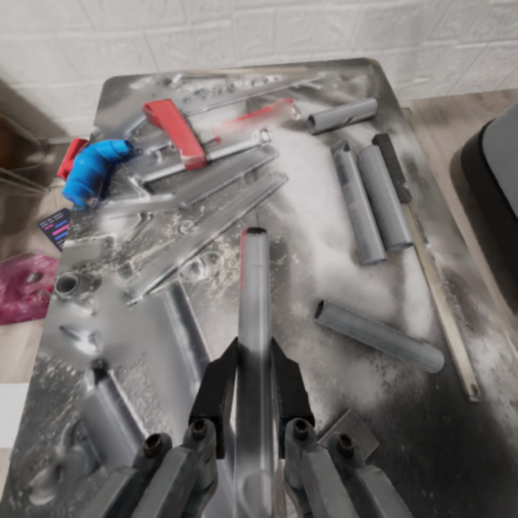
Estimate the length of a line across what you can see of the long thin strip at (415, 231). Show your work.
True span ≈ 29.4 cm
Edge pixels: (379, 133), (478, 401)
Span in the image = √((478 − 379)² + (401 − 133)²) = 286 px
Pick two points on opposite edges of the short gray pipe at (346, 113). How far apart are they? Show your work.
True span ≈ 9.5 cm
Edge pixels: (306, 125), (377, 105)
Span in the image = √((377 − 306)² + (125 − 105)²) = 74 px
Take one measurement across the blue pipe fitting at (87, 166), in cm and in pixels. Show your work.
True span ≈ 8.3 cm
Edge pixels: (65, 198), (107, 140)
Span in the image = √((107 − 65)² + (198 − 140)²) = 72 px
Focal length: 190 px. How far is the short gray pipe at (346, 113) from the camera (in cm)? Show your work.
Depth = focal length × true span / span in the image = 190 × 9.5 / 74 = 24.4 cm
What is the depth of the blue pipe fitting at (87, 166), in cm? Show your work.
Depth = focal length × true span / span in the image = 190 × 8.3 / 72 = 21.9 cm
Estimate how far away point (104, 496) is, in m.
0.04
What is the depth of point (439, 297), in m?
0.19
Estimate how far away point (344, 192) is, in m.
0.22
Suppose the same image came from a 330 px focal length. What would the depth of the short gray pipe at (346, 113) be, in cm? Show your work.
Depth = focal length × true span / span in the image = 330 × 9.5 / 74 = 42.4 cm
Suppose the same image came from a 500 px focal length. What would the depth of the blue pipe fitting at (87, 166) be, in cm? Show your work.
Depth = focal length × true span / span in the image = 500 × 8.3 / 72 = 57.6 cm
